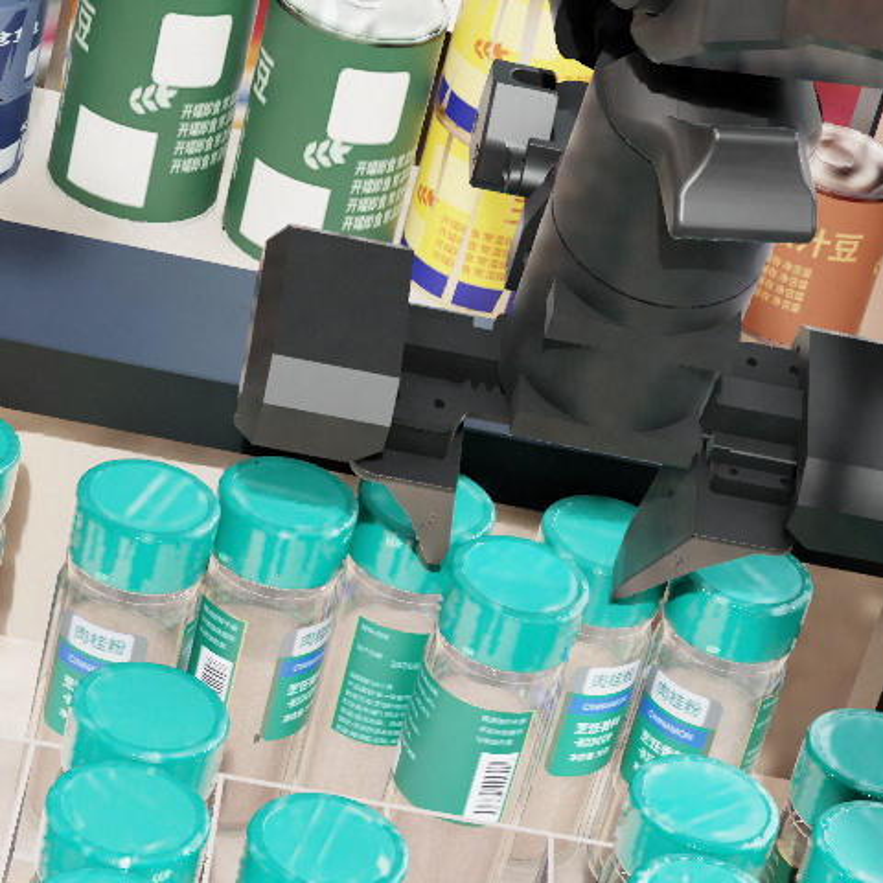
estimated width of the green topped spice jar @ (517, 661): 4.2 cm
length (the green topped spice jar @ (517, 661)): 8.4 cm
